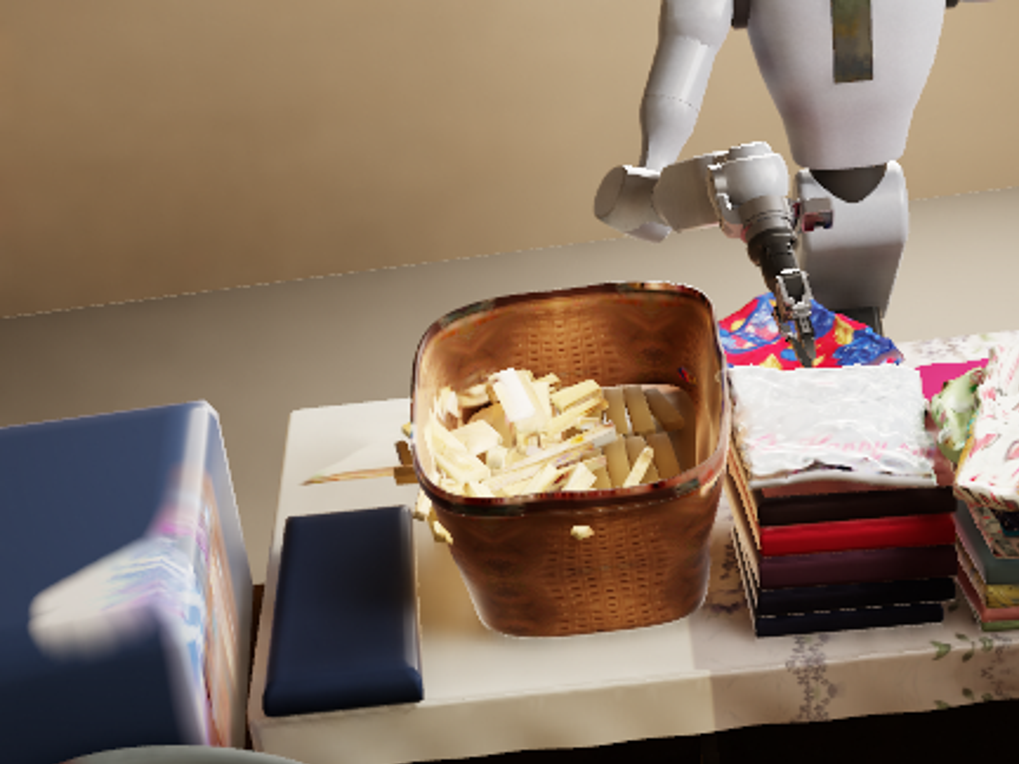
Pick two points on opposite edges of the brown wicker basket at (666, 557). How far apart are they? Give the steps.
True span ~ 38.0 cm
Edges: (415, 476), (728, 446)
Apparent span = sqrt((728 - 415)**2 + (476 - 446)**2) = 314 px
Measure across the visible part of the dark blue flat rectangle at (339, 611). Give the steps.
True span ~ 18.5 cm
Edges: (273, 615), (419, 607)
Apparent span = sqrt((419 - 273)**2 + (615 - 607)**2) = 146 px
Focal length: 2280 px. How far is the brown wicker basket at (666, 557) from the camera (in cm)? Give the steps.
Depth = focal length * true span / apparent span = 2280 * 38.0 / 314 = 275.9 cm
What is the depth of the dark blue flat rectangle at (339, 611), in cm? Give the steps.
Depth = focal length * true span / apparent span = 2280 * 18.5 / 146 = 288.9 cm
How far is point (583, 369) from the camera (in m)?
3.19
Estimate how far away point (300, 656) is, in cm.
278.9
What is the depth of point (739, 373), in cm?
288.8
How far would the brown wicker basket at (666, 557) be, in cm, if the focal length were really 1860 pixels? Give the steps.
Depth = focal length * true span / apparent span = 1860 * 38.0 / 314 = 225.1 cm
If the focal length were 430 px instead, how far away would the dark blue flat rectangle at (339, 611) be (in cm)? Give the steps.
Depth = focal length * true span / apparent span = 430 * 18.5 / 146 = 54.5 cm
